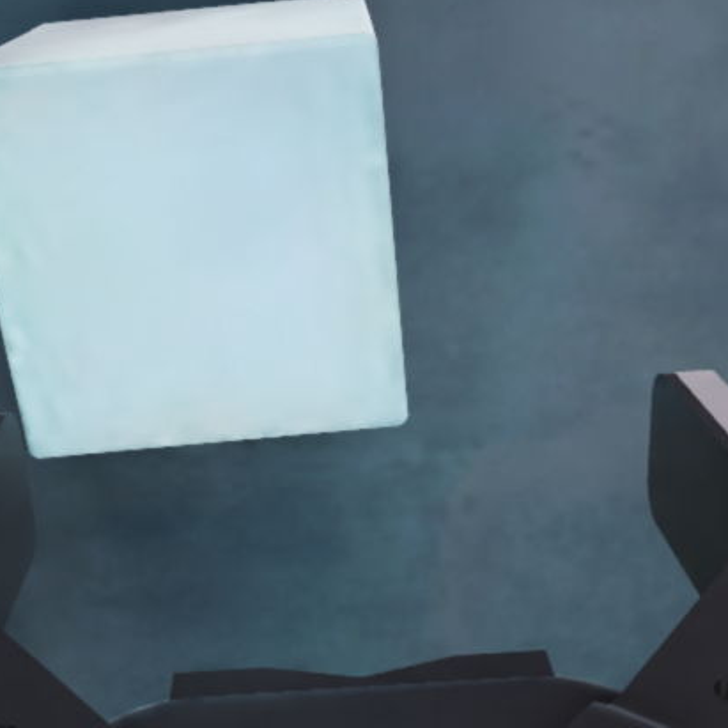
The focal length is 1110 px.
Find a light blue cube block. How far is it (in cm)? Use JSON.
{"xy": [195, 188], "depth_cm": 18.6}
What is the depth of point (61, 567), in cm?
29.6
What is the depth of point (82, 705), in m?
0.078
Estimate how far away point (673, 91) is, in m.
0.247
